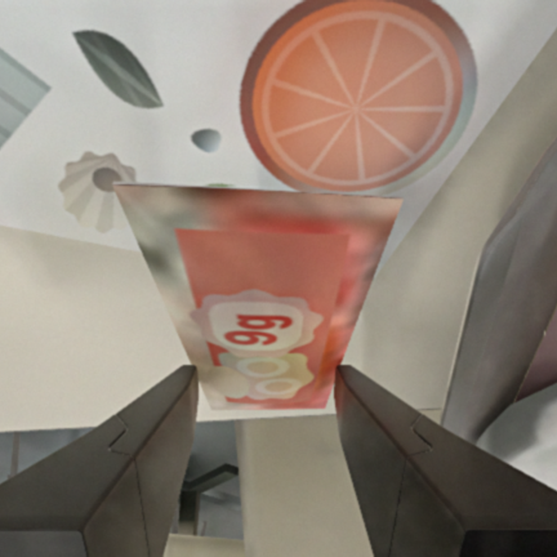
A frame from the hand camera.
Aligning the TCP with the dark tray at column 485, row 370 requires a shift to the right.
